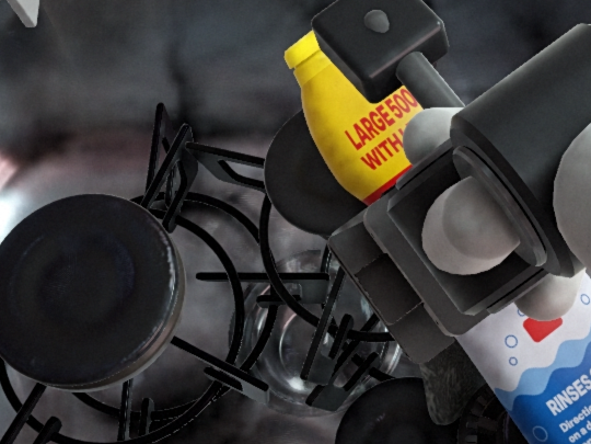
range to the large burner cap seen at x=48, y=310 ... 80.5 cm
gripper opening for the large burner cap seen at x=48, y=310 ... 10.1 cm
